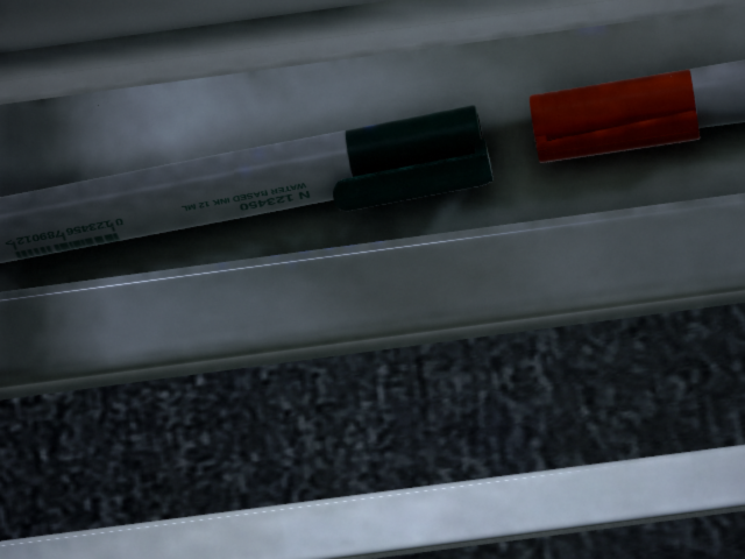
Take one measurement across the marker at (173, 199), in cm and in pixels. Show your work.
True size ≈ 1.7 cm
Endpoints: (166, 164), (179, 229)
Apparent size = √((179 - 166)² + (229 - 164)²) = 66 px
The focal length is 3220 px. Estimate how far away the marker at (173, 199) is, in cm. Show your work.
Depth = focal length × true size / apparent size = 3220 × 1.7 / 66 = 82.9 cm
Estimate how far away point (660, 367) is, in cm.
149.7
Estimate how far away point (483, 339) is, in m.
1.51
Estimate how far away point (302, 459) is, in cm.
150.3
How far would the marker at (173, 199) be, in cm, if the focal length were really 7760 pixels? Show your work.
Depth = focal length × true size / apparent size = 7760 × 1.7 / 66 = 199.9 cm
